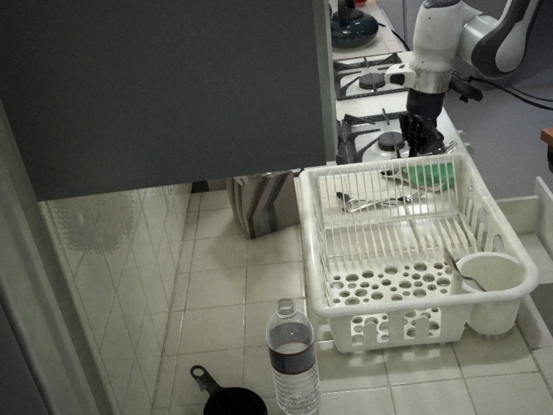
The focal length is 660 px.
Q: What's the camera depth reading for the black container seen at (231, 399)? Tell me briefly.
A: Maybe 962 mm.
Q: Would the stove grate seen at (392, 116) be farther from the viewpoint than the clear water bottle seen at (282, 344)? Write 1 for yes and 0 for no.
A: 1
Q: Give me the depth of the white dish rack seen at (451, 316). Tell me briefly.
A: I'd say 993 mm.
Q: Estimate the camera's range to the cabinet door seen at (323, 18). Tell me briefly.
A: Approximately 565 mm.
